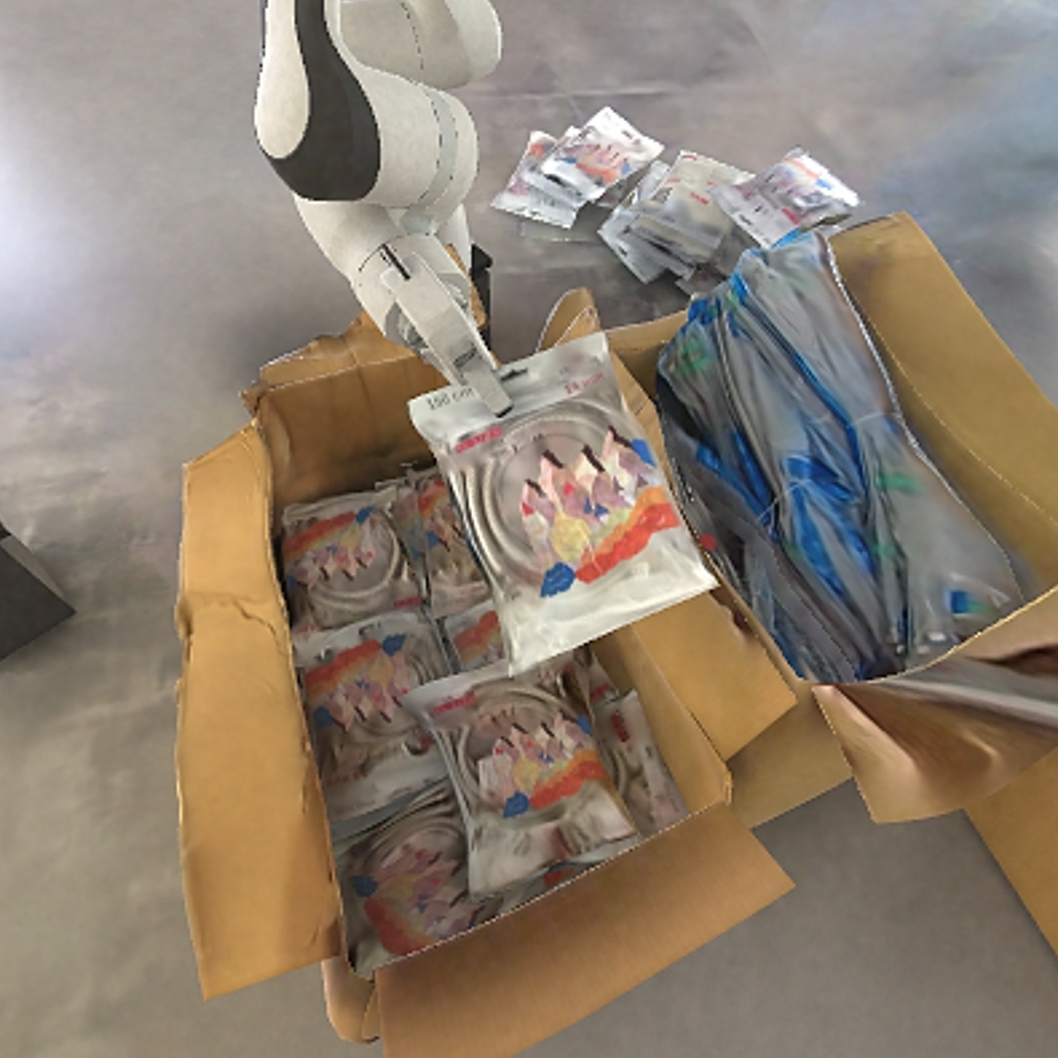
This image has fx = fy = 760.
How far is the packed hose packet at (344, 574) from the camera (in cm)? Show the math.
Physical size ≈ 15.2 cm
Endpoints: (286, 587), (406, 562)
Size in pixels = sqrt((406 - 286)^2 + (587 - 562)^2) = 123 px
Distance from the camera = focal length * physical size / size in pixels = 760 * 15.2 / 123 = 93.9 cm
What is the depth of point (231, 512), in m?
0.844
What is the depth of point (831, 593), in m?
0.998
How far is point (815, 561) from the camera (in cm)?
100.8
